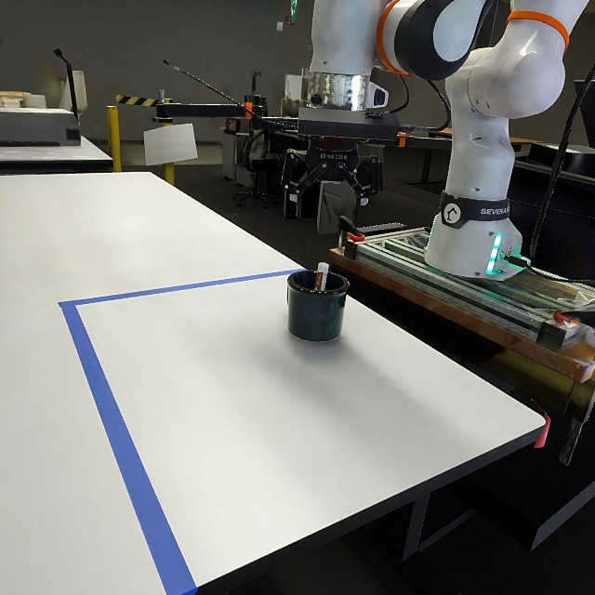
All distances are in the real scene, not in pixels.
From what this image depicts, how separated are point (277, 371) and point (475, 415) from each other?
281 millimetres

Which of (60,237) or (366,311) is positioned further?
(60,237)

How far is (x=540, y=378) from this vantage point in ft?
2.649

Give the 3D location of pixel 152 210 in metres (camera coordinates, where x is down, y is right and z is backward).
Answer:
(-0.269, -0.447, -1.522)

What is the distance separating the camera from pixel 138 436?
1.897 feet

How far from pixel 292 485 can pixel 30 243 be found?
3.149 feet

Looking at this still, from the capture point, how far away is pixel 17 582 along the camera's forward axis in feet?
1.332

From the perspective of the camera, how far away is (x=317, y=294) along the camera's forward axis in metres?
0.778

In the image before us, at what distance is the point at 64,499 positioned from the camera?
487mm

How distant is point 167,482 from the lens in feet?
1.692

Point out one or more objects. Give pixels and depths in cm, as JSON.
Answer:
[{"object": "dark teal mug", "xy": [311, 310], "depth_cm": 79.4}]

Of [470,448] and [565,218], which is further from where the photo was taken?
[565,218]

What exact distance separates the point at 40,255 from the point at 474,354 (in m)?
0.942

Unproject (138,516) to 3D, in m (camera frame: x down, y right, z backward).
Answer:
(0.211, -0.153, -0.474)

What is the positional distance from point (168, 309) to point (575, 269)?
827 millimetres

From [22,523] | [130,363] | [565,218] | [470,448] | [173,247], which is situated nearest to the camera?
[22,523]

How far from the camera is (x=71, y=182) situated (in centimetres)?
180.4

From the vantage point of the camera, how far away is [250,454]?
0.564 m
